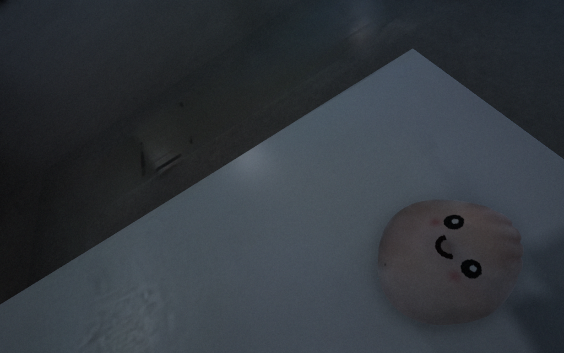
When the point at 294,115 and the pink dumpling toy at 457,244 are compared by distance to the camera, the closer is the pink dumpling toy at 457,244.
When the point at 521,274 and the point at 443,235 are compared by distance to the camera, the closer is the point at 443,235.
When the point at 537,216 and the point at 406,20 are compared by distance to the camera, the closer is the point at 537,216.
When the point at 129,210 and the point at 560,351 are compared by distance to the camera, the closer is the point at 560,351.
